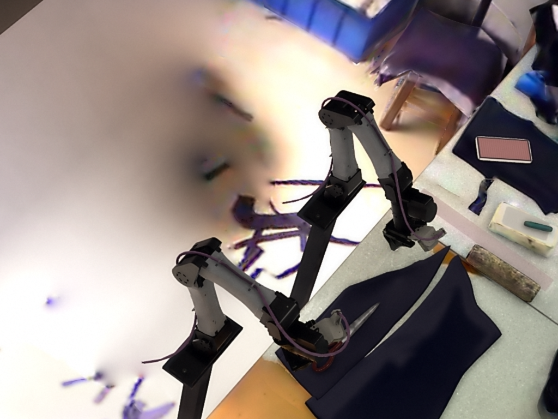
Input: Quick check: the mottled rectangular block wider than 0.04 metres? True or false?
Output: true
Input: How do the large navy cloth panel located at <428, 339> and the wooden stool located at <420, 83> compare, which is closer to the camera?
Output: the large navy cloth panel
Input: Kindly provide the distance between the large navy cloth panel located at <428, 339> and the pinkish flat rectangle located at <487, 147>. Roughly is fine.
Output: 0.7 metres
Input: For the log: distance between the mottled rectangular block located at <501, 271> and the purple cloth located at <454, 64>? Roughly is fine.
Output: 1.3 metres
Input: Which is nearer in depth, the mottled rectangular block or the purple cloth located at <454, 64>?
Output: the mottled rectangular block
